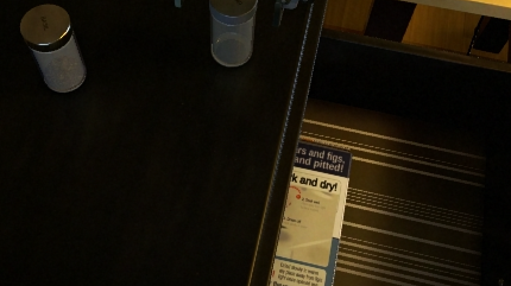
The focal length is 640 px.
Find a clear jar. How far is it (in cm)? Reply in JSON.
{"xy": [231, 55], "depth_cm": 63.9}
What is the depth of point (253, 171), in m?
0.608
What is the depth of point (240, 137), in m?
0.626
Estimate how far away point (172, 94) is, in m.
0.648
